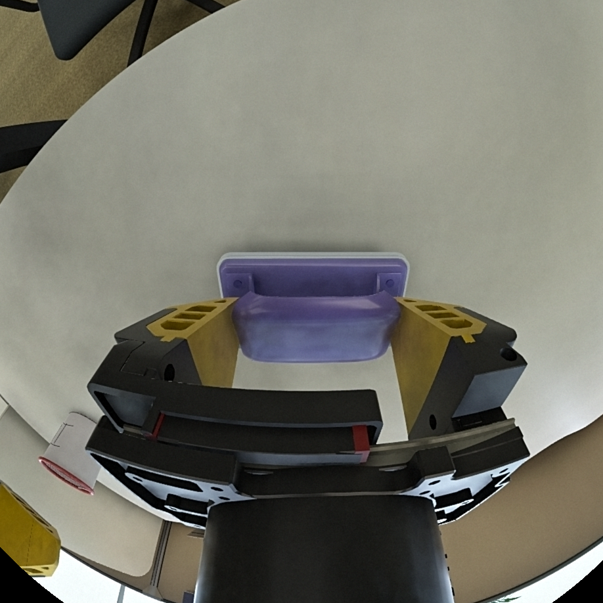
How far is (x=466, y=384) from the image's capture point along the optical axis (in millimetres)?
69

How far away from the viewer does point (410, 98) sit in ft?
0.412

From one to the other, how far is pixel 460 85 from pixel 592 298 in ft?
0.888

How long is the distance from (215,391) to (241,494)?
23 millimetres

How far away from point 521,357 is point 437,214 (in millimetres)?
122

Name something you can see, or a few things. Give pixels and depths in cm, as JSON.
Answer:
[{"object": "purple hole punch", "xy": [307, 319], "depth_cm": 11.5}]

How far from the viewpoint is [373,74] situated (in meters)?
0.119

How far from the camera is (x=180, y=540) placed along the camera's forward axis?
61.3cm

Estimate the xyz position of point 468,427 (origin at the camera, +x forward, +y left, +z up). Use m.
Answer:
(0.072, -0.049, -0.040)

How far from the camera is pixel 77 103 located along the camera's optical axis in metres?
0.720

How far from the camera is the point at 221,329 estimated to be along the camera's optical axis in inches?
4.41

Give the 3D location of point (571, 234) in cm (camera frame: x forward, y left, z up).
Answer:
(16.5, -22.9, 4.6)

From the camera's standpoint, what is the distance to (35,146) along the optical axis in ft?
0.722

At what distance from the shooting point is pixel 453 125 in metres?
0.132

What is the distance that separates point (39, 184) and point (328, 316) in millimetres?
241

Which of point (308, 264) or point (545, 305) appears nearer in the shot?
point (308, 264)

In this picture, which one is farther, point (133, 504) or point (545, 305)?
point (133, 504)

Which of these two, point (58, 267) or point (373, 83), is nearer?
point (373, 83)
